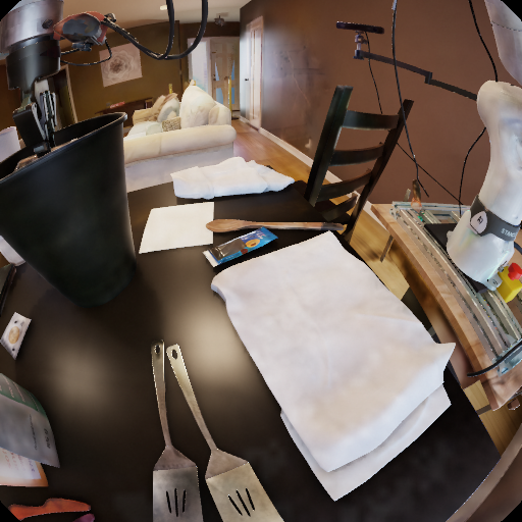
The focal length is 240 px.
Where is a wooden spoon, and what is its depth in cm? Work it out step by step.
Position in the image: (227, 226)
Opposite edges: (205, 225), (342, 225)
Size in the image = 342 − 205 = 137 px
Physical size ≈ 30.0 cm
Distance from the camera = focal length × physical size / size in the image = 240 × 30.0 / 137 = 52.6 cm
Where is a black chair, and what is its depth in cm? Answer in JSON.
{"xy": [338, 112], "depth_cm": 50.8}
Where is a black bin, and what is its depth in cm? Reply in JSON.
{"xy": [60, 194], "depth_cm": 20.0}
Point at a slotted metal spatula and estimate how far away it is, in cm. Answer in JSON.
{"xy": [170, 478], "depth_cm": 18.2}
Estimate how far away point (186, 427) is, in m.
0.238
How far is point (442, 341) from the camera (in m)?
0.386
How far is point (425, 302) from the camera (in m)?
0.446
